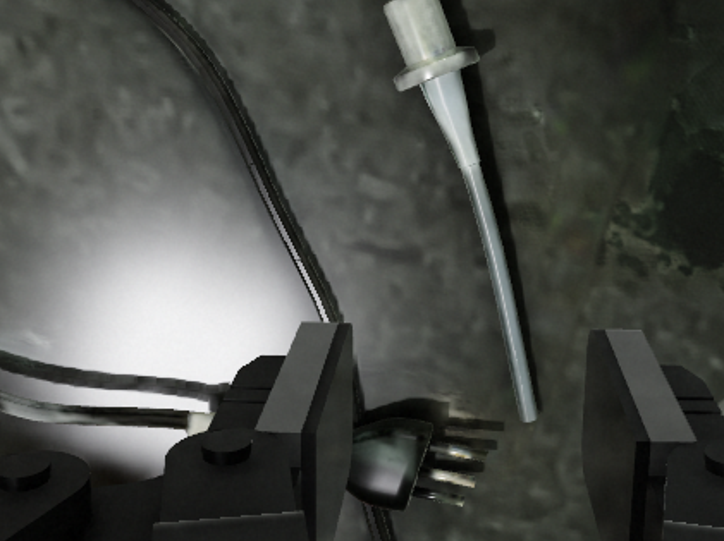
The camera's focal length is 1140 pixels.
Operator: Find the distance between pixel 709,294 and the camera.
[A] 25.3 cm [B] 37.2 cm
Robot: B
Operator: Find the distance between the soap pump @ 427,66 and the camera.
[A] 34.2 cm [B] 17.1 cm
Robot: A
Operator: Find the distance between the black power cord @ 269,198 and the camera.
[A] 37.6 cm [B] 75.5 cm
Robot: A
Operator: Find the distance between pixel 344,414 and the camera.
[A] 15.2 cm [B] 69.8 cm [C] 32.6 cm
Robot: A
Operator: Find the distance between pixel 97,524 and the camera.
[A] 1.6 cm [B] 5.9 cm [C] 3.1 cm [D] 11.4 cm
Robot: D
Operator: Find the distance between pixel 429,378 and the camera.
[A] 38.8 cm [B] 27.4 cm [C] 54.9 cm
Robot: A
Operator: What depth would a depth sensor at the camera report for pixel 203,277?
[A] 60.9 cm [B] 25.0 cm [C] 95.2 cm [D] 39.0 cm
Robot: D
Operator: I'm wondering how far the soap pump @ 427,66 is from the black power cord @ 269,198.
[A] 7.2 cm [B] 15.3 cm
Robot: A
